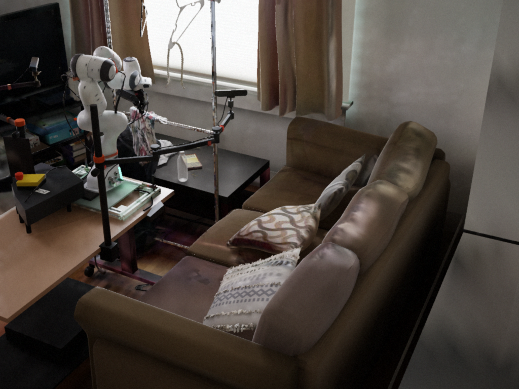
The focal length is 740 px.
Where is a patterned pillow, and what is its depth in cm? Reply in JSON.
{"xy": [275, 238], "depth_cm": 363.2}
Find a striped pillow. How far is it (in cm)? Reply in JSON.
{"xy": [338, 185], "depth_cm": 398.5}
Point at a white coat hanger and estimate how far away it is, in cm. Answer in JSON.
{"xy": [170, 42], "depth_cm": 396.8}
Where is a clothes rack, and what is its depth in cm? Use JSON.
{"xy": [214, 64], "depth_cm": 400.9}
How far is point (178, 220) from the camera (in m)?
5.032
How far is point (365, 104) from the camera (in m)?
4.817
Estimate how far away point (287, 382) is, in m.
2.759
